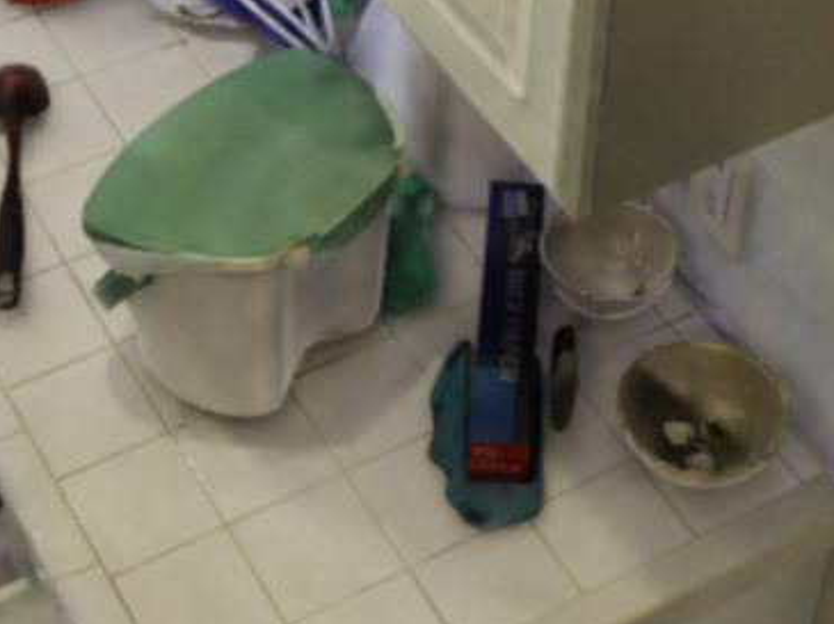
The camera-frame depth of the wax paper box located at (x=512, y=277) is 2.0m.
